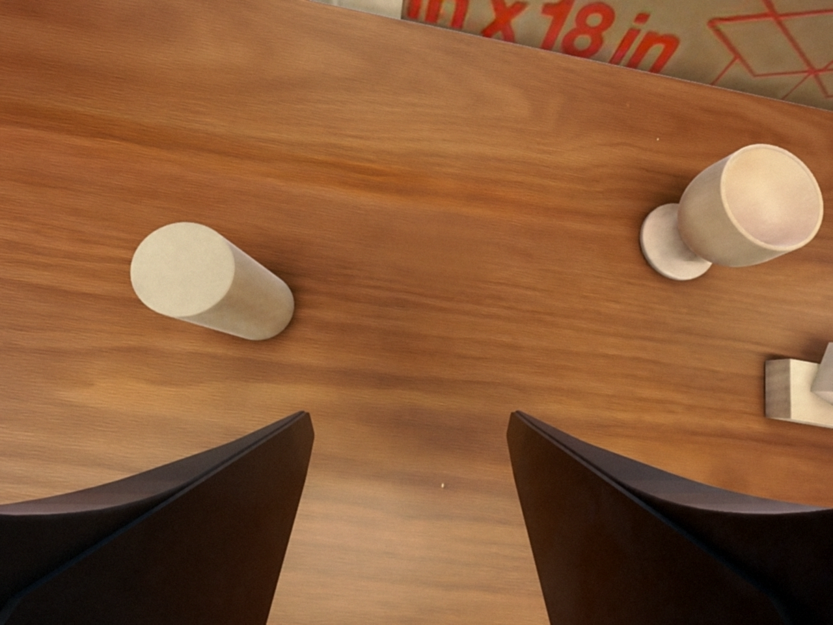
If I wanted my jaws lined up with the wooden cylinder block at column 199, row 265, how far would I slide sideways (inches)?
Estimate: 2.7 inches to the left.
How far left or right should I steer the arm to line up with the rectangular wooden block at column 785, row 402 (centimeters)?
18.0 centimeters to the right to line up with the rectangular wooden block at column 785, row 402.
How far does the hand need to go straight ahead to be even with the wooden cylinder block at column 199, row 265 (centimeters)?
I'd say 4.1 centimeters.
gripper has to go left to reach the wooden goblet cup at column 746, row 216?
No.
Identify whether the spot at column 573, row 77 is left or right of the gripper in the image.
Looks like right.
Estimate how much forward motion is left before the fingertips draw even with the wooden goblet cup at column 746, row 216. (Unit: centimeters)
Still 10.7 centimeters.
